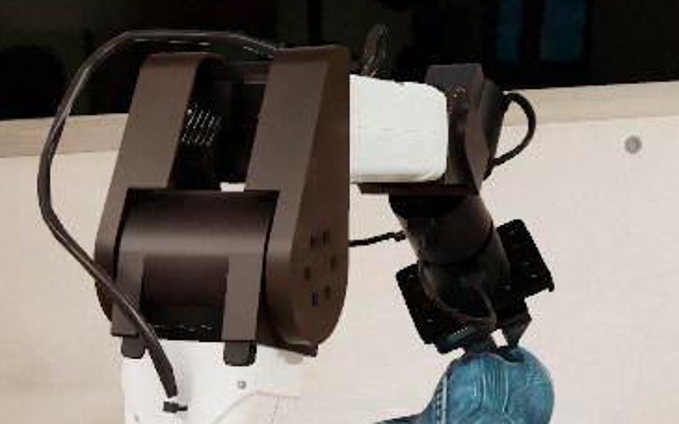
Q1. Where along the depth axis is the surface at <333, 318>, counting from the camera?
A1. I'd estimate 469 mm.

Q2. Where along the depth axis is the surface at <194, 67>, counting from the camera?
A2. I'd estimate 479 mm.

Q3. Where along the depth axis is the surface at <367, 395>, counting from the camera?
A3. I'd estimate 1180 mm.

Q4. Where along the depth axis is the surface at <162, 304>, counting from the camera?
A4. I'd estimate 451 mm.

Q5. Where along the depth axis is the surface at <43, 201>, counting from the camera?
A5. I'd estimate 446 mm.

